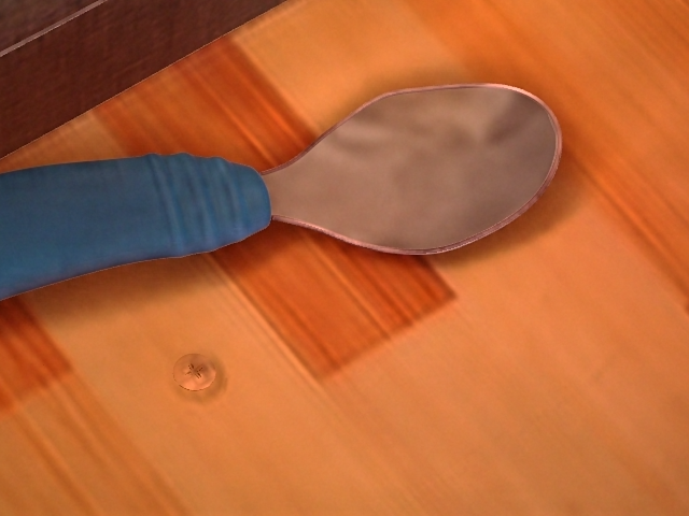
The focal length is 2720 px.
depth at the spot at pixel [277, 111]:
477 mm
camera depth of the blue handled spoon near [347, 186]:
467 mm
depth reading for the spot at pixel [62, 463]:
436 mm
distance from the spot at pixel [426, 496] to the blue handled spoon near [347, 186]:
59 mm
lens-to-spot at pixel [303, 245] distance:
463 mm
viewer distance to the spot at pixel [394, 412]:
447 mm
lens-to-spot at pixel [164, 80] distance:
479 mm
